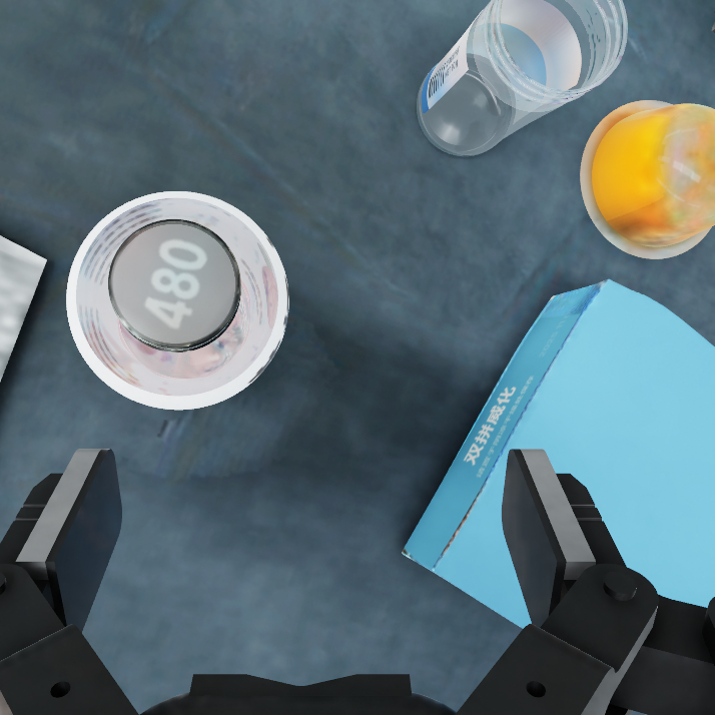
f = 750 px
- the orange jelly at (648, 150) forward offset from the gripper tips along the gripper's pointing direction: 24.5 cm
- the clear jar at (537, 15) lateral displacement from the gripper axis: right by 9.8 cm
- EE-frame delta to point (113, 60): left by 10.4 cm; up by 6.5 cm; forward by 25.5 cm
- point (338, 233) separation from fingertips: 23.9 cm
